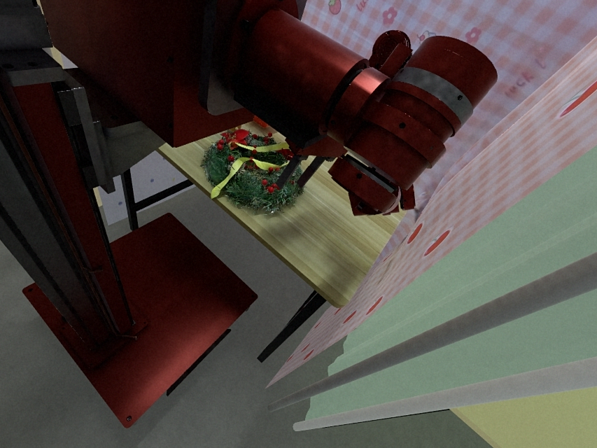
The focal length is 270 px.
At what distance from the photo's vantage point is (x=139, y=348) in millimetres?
813

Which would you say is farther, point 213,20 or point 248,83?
point 248,83

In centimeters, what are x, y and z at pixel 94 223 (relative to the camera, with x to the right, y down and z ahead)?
(-34.6, 0.0, 42.2)

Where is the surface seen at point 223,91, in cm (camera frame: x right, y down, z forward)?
(-8.8, -15.4, 30.3)

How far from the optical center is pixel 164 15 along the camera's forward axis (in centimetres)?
24.9

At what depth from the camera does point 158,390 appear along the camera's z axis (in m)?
0.77

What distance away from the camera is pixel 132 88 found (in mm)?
336

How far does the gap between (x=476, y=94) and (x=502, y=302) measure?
242 mm

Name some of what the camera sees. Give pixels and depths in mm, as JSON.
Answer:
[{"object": "yellow ribbon", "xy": [238, 161], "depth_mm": 686}]

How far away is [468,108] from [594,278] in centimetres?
20.0

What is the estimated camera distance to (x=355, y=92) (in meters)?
0.25

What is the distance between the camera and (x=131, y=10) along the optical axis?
26.9 centimetres

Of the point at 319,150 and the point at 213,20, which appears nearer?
the point at 213,20

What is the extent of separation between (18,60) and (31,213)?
0.705 feet

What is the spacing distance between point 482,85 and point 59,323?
113.3 centimetres

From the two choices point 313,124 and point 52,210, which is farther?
point 52,210

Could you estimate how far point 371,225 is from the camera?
84.2cm

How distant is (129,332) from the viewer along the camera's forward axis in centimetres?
81.7
